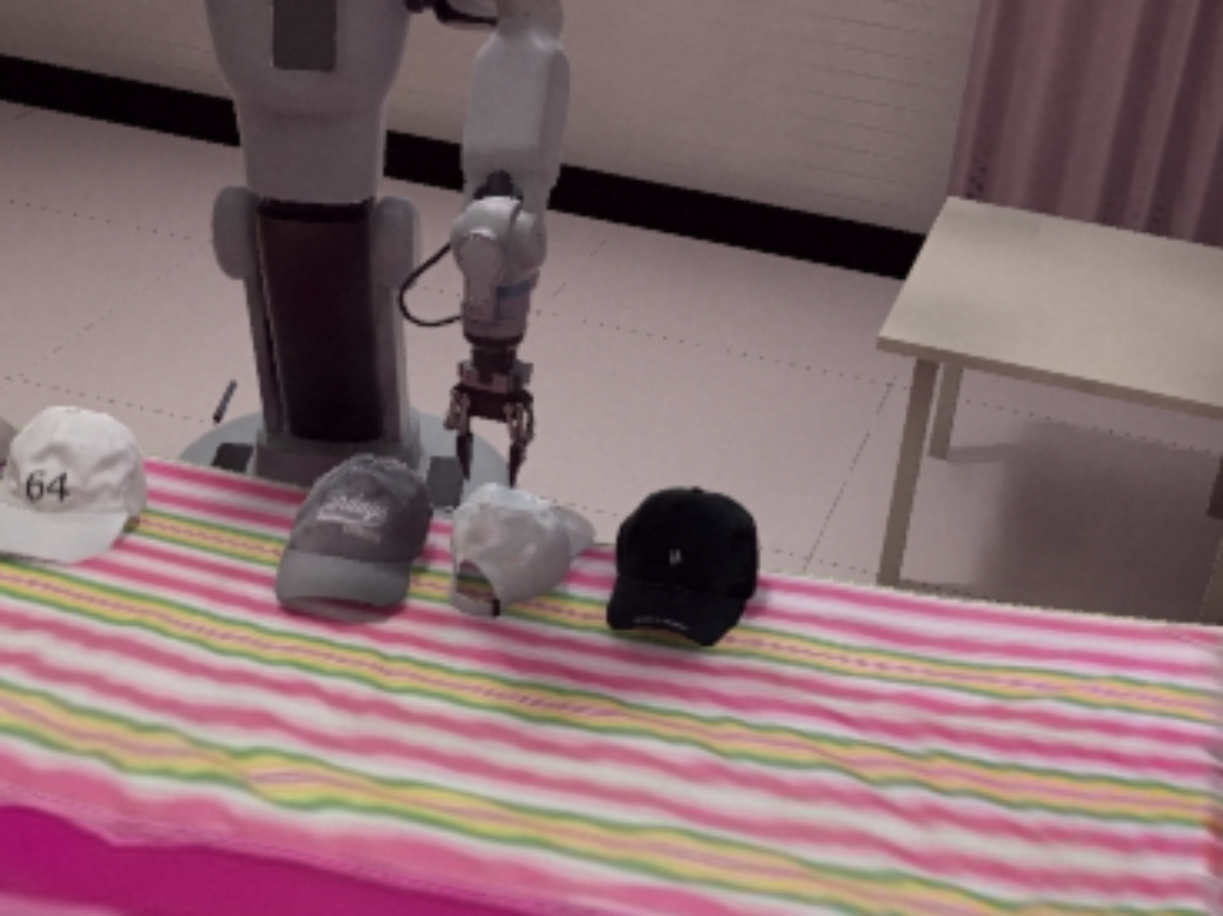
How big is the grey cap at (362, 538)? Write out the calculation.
Real span ~ 14.9 cm
Opposite edges: (297, 516), (416, 556)
Span in pixels = sqrt((416 - 297)**2 + (556 - 516)**2) = 126 px
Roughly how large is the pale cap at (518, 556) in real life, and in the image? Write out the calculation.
Real span ~ 15.3 cm
Opposite edges: (447, 541), (569, 568)
Span in pixels = sqrt((569 - 447)**2 + (568 - 541)**2) = 125 px
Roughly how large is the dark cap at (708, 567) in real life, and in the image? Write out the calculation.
Real span ~ 17.7 cm
Opposite edges: (617, 552), (759, 576)
Span in pixels = sqrt((759 - 617)**2 + (576 - 552)**2) = 144 px
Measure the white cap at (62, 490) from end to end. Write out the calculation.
Real span ~ 16.3 cm
Opposite edges: (6, 465), (127, 519)
Span in pixels = sqrt((127 - 6)**2 + (519 - 465)**2) = 133 px
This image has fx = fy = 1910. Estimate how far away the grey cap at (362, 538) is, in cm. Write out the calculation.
Distance from the camera = focal length * real span / span in pixels = 1910 * 14.9 / 126 = 225.9 cm
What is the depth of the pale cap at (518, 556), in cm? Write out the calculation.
Distance from the camera = focal length * real span / span in pixels = 1910 * 15.3 / 125 = 233.8 cm
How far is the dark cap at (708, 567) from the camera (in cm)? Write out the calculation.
Distance from the camera = focal length * real span / span in pixels = 1910 * 17.7 / 144 = 234.8 cm
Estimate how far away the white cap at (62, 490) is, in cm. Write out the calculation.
Distance from the camera = focal length * real span / span in pixels = 1910 * 16.3 / 133 = 234.1 cm
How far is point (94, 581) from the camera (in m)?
2.212
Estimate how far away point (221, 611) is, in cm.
218.6
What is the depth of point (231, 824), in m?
1.866
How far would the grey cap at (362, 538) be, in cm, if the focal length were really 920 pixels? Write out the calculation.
Distance from the camera = focal length * real span / span in pixels = 920 * 14.9 / 126 = 108.8 cm
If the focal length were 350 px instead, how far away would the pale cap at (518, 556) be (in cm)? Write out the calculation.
Distance from the camera = focal length * real span / span in pixels = 350 * 15.3 / 125 = 42.8 cm
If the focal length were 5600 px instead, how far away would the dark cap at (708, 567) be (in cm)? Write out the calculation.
Distance from the camera = focal length * real span / span in pixels = 5600 * 17.7 / 144 = 688.3 cm
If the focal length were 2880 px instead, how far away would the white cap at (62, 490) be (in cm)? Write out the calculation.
Distance from the camera = focal length * real span / span in pixels = 2880 * 16.3 / 133 = 353.0 cm
